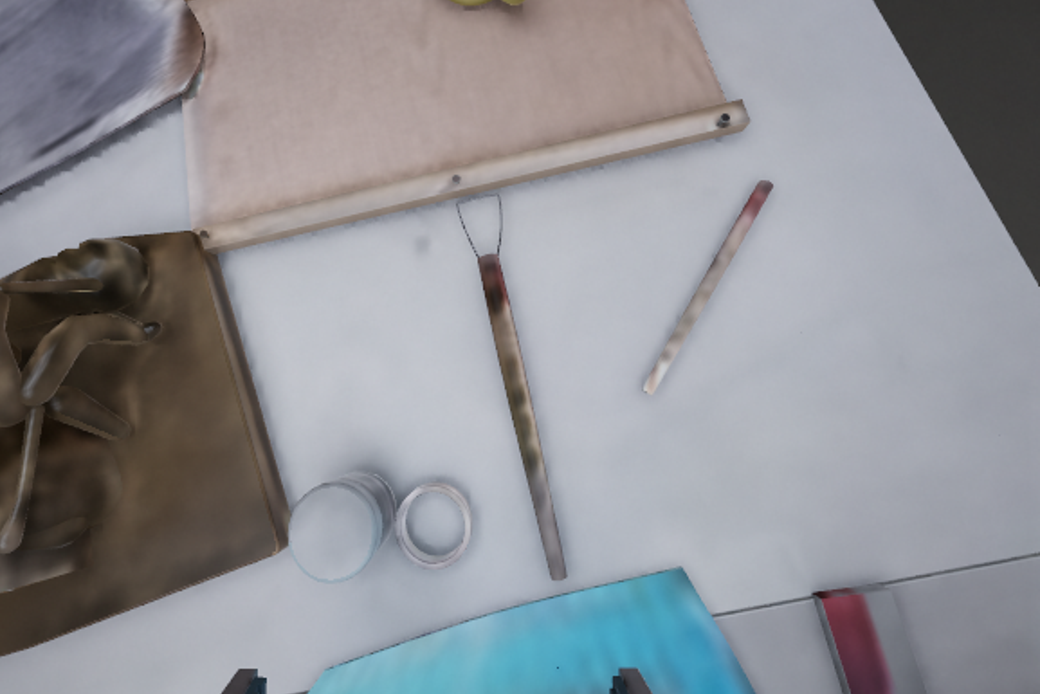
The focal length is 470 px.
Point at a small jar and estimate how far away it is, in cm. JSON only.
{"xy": [337, 539], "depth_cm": 28.8}
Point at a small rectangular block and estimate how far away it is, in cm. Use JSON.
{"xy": [893, 684], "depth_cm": 27.8}
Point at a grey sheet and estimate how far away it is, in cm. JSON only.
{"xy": [105, 18], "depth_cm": 46.4}
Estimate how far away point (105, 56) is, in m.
0.46
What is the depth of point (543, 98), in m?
0.40
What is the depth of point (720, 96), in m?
0.38
